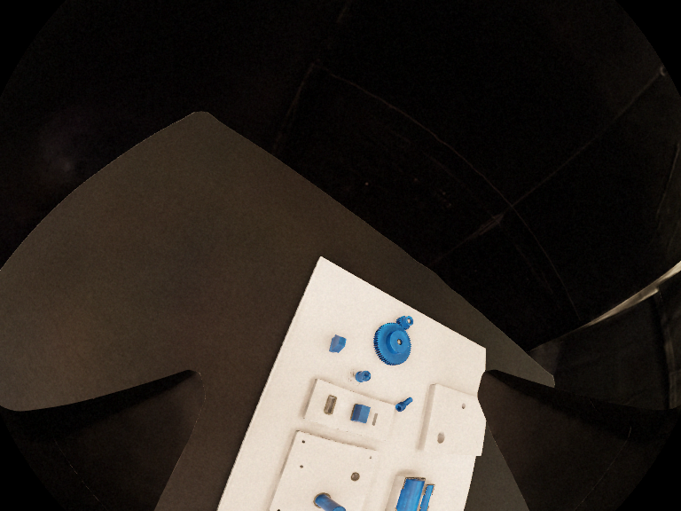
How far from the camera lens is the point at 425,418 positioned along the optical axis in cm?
31.1

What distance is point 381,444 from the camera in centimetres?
26.8

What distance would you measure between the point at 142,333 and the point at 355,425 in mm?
264

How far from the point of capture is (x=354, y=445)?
250mm

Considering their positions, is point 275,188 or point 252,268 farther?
point 275,188

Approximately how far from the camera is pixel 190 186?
0.324m

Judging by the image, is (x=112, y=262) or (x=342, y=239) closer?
(x=112, y=262)

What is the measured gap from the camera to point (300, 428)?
0.240m

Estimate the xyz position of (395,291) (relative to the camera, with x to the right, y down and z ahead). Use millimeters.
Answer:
(90, 59, 413)

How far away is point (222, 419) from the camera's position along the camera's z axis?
0.701 ft

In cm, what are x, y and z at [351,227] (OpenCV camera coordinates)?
(1.9, -4.7, 43.1)

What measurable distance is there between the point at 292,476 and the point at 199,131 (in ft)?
1.727

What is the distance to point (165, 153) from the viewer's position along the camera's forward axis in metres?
0.325

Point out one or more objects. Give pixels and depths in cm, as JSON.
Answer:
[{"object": "large blue cylinder", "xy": [409, 501], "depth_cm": 20.9}, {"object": "blue round disc", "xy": [386, 334], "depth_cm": 34.3}]

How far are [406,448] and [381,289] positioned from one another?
245 millimetres

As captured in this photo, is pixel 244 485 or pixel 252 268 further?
pixel 252 268

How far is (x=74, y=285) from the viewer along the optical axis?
185mm

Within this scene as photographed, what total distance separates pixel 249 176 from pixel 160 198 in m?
0.146
